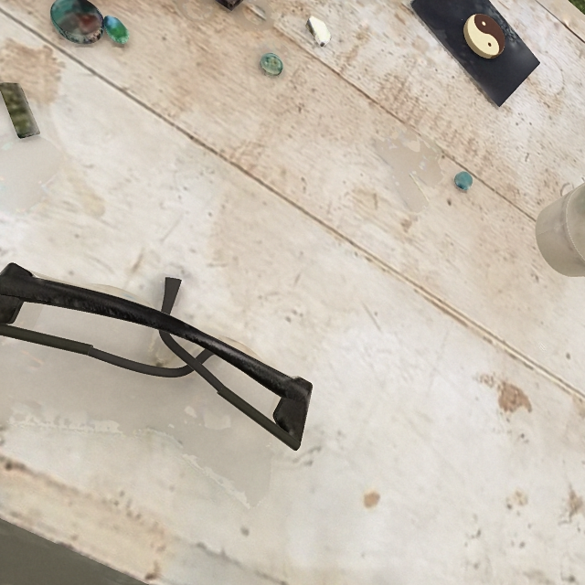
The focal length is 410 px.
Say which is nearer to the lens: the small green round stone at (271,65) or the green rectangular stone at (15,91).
The green rectangular stone is nearer.
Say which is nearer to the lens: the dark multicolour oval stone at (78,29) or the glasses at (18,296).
The glasses is nearer.
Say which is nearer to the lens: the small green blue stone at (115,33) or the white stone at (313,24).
The small green blue stone is nearer.
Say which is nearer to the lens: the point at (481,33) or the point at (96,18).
The point at (96,18) is nearer.
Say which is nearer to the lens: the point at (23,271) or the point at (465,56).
The point at (23,271) is nearer.
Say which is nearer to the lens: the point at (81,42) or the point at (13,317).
The point at (13,317) is nearer.
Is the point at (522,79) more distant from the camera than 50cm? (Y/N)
N
